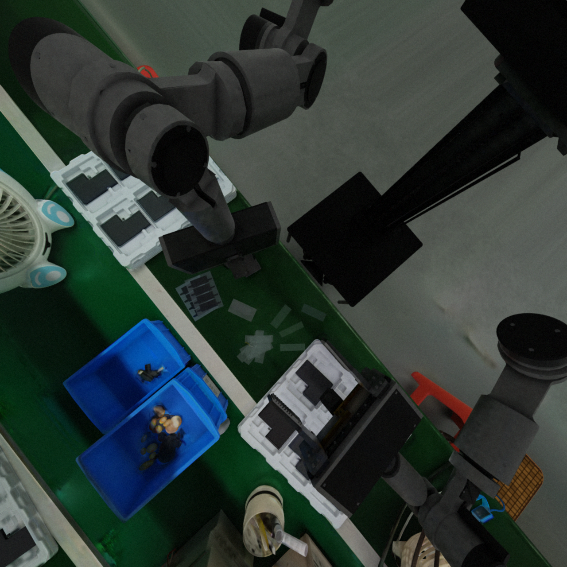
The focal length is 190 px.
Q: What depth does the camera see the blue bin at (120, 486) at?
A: 33.5 cm
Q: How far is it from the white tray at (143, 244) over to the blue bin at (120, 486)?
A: 46.2 cm
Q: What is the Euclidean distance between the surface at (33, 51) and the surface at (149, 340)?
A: 47.2 cm
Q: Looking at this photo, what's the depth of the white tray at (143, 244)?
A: 44.5 cm
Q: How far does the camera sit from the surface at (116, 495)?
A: 32.3 cm
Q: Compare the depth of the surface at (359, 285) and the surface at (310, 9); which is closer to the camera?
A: The surface at (310, 9)
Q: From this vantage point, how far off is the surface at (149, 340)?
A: 45.2 cm
